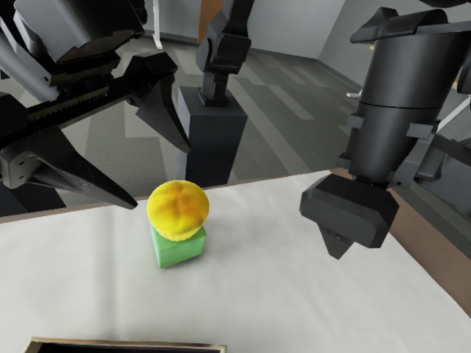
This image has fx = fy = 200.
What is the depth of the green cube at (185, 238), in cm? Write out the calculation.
Real size ≈ 7.4 cm
Opposite edges: (154, 246), (206, 233)
Size in the image = √((206 − 154)² + (246 − 233)²) = 54 px
Depth = focal length × real size / size in the image = 200 × 7.4 / 54 = 27.4 cm
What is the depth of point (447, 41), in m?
0.124
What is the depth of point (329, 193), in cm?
14.9
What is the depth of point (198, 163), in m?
0.533
